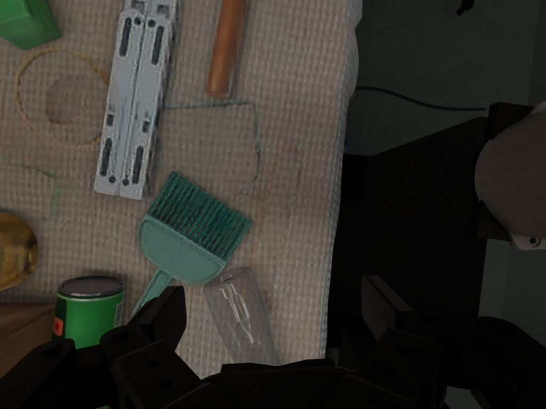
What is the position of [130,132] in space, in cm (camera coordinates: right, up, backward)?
(-17.6, 8.9, -36.4)

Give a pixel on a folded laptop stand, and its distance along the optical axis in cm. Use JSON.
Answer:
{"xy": [116, 164], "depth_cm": 36.5}

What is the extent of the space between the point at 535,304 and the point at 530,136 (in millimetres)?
1176

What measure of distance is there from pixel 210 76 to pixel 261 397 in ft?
1.152

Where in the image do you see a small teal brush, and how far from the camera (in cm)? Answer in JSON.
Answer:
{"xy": [158, 240], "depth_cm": 37.5}

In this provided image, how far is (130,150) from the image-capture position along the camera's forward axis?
365 mm

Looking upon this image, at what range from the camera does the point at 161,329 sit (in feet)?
0.360

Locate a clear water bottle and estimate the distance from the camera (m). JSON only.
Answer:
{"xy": [247, 324], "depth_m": 0.328}

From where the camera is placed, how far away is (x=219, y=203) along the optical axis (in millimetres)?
376

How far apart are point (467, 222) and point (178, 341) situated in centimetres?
39.4

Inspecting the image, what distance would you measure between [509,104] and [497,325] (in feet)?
1.284

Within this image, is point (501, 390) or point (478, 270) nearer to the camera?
point (501, 390)

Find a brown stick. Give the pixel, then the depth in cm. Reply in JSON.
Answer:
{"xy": [235, 20], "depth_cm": 34.7}

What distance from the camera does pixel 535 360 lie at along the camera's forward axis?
0.075 metres

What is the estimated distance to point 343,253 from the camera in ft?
3.157

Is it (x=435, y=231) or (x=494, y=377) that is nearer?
(x=494, y=377)

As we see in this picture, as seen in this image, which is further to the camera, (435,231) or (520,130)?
(435,231)

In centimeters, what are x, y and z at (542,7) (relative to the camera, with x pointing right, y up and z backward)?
(99.1, 72.7, -108.3)

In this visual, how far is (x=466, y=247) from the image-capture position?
0.959 metres

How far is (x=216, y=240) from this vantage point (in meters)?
0.377

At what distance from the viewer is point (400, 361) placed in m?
0.070
